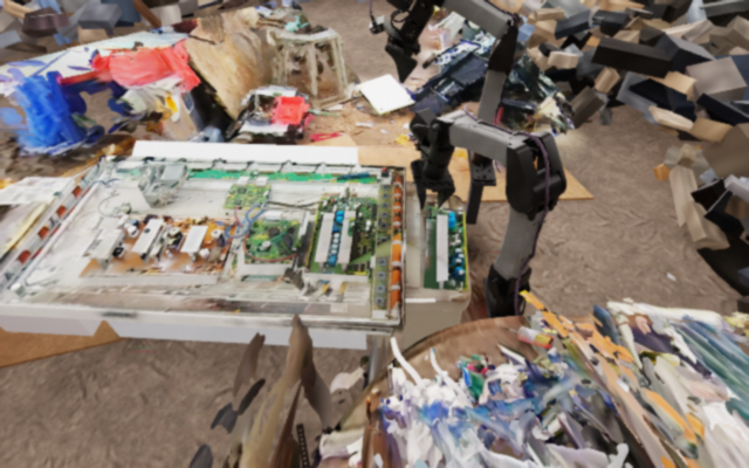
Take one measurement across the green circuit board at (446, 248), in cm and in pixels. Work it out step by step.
Actual size ≈ 11.7 cm
Endpoints: (425, 248), (466, 248)
Size in pixels = 466 − 425 = 41 px
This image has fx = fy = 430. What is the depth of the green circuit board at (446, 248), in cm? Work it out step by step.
Distance from the camera = focal length × actual size ÷ size in pixels = 430 × 11.7 ÷ 41 = 122.7 cm
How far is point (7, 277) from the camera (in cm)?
109.9
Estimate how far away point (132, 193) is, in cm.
134.6
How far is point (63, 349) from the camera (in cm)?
132.0
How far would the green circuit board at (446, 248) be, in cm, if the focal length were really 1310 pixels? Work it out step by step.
Distance from the camera = focal length × actual size ÷ size in pixels = 1310 × 11.7 ÷ 41 = 373.8 cm
